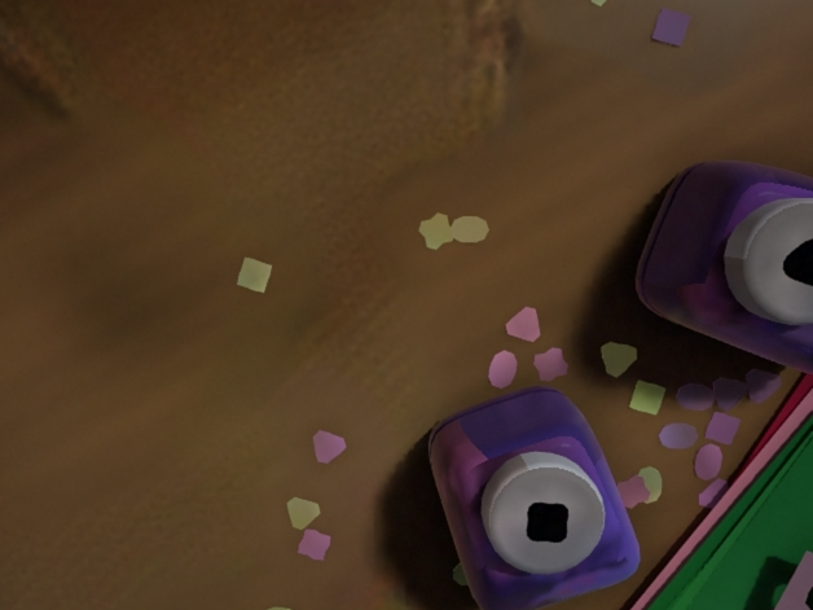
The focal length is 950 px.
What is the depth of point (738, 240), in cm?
11.9
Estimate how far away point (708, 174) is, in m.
0.13
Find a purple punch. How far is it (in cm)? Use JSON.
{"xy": [563, 513], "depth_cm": 12.3}
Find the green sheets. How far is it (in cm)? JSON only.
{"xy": [735, 522], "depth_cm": 15.2}
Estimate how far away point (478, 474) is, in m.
0.13
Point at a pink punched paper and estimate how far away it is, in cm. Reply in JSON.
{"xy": [803, 575], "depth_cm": 14.5}
